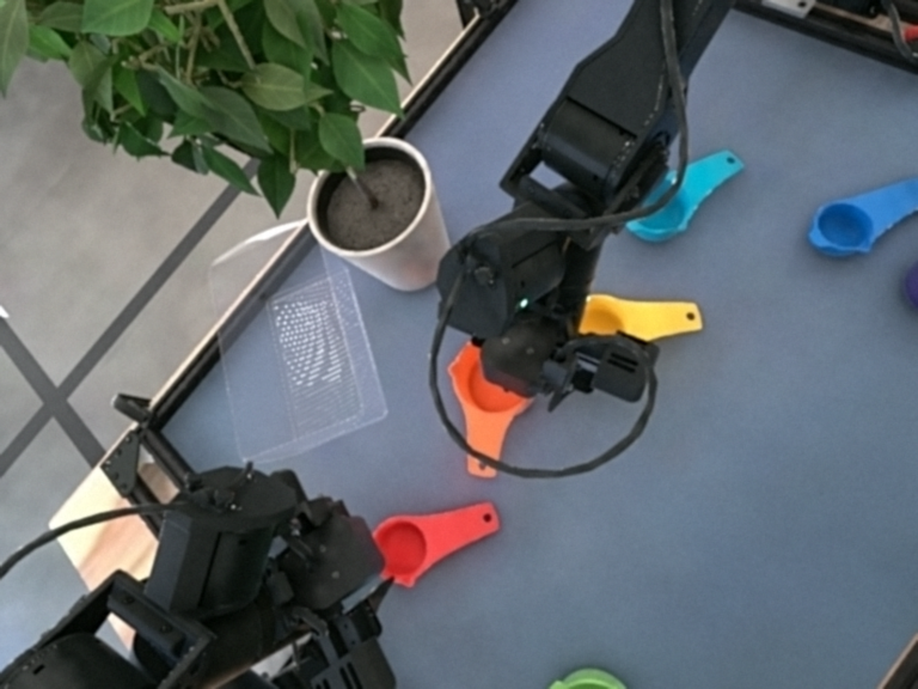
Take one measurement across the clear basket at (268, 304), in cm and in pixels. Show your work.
Real size ≈ 15.4 cm
Opposite edges: (222, 358), (362, 319)
Size in pixels = √((362 - 222)² + (358 - 319)²) = 145 px
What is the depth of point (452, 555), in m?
0.526
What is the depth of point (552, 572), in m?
0.499
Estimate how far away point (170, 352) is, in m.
1.752
